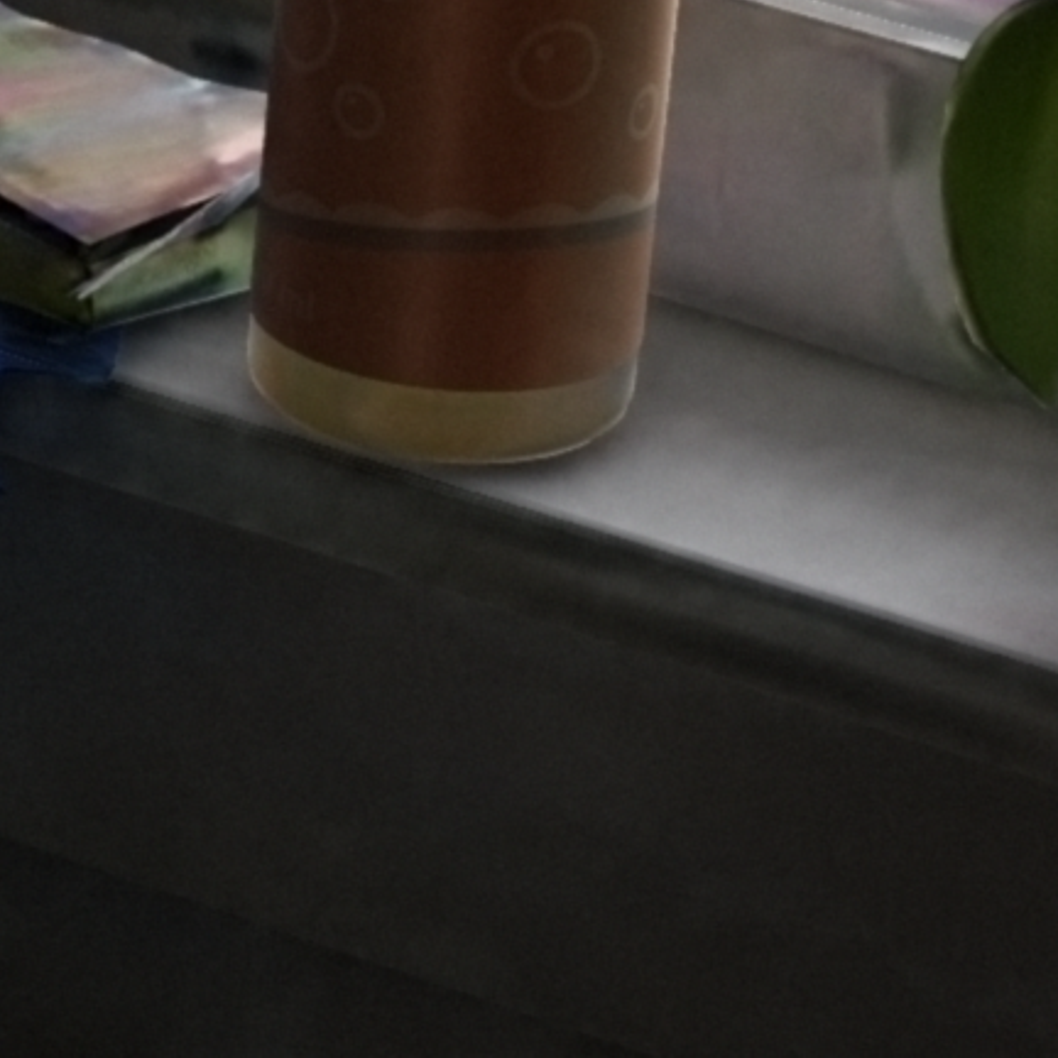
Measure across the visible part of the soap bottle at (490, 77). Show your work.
True span ≈ 6.7 cm
Edges: (269, 58), (668, 93)
Span in pixels = √((668 − 269)² + (93 − 58)²) = 401 px
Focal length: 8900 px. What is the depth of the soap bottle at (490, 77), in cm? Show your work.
Distance = focal length × true span / span in pixels = 8900 × 6.7 / 401 = 148.7 cm
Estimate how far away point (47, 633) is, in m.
1.56
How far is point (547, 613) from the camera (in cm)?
149.6
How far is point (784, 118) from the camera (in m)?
1.57
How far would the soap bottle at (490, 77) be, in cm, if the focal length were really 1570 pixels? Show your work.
Distance = focal length × true span / span in pixels = 1570 × 6.7 / 401 = 26.2 cm
